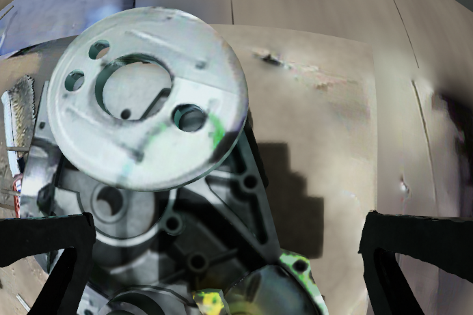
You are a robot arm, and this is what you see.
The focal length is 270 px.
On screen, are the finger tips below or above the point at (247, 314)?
above
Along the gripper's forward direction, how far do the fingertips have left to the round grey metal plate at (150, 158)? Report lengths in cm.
about 11.4 centimeters
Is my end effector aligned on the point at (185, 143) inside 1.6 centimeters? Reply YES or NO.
NO
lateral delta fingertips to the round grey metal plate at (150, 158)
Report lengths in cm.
left: 6.1 centimeters
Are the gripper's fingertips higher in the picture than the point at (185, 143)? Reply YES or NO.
NO
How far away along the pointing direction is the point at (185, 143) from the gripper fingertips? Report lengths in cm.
about 11.9 centimeters
